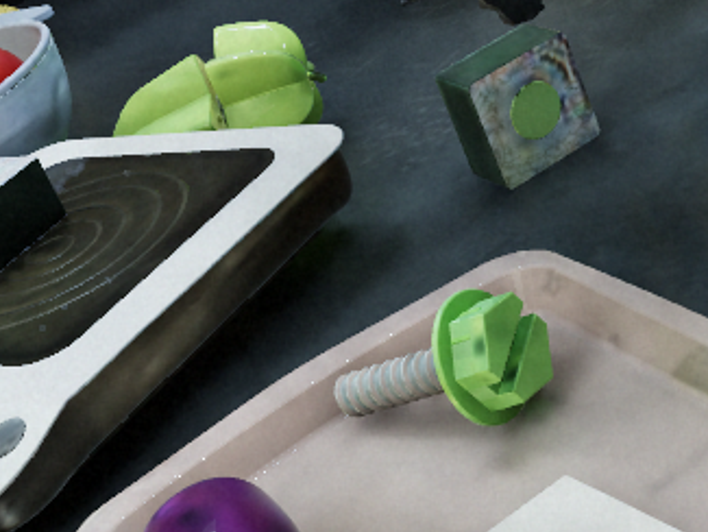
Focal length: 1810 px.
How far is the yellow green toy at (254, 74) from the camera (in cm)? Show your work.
Actual size ≈ 3.8 cm
Endpoints: (209, 77), (313, 71)
Size in the image = √((313 - 209)² + (77 - 71)²) = 104 px
Depth = focal length × actual size / size in the image = 1810 × 3.8 / 104 = 66.1 cm
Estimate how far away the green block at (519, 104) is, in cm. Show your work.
Actual size ≈ 4.3 cm
Endpoints: (455, 131), (581, 80)
Size in the image = √((581 - 455)² + (131 - 80)²) = 136 px
Depth = focal length × actual size / size in the image = 1810 × 4.3 / 136 = 57.2 cm
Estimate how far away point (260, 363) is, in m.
0.52
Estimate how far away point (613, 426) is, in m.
0.42
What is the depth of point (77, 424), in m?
0.47
